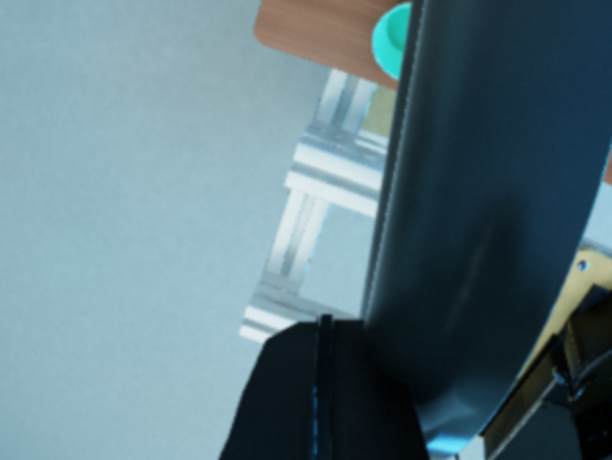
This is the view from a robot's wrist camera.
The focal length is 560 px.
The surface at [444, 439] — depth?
roughly 100 millimeters
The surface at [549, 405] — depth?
roughly 397 millimeters
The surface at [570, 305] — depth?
roughly 400 millimeters
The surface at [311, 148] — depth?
roughly 394 millimeters
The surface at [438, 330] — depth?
roughly 79 millimeters
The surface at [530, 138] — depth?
roughly 62 millimeters
